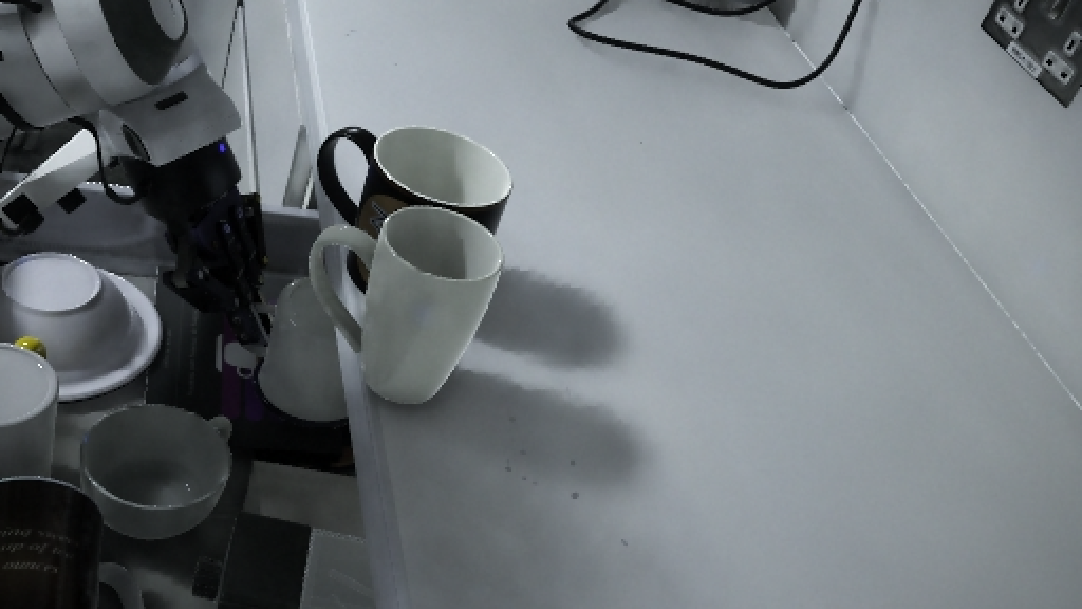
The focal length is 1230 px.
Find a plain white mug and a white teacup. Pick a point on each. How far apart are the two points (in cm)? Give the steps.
Plain white mug: pixel (430, 248), depth ≈ 72.6 cm
White teacup: pixel (144, 493), depth ≈ 86.0 cm
Gap in the image plane ≈ 26.7 cm
Depth gap = 86.0 - 72.6 = 13.4 cm
Total distance = sqrt(gap in the image plane^2 + depth gap^2) = sqrt(26.7^2 + 13.4^2) = 29.9 cm
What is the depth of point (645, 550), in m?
0.69
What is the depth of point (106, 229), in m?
1.03
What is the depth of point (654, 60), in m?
1.25
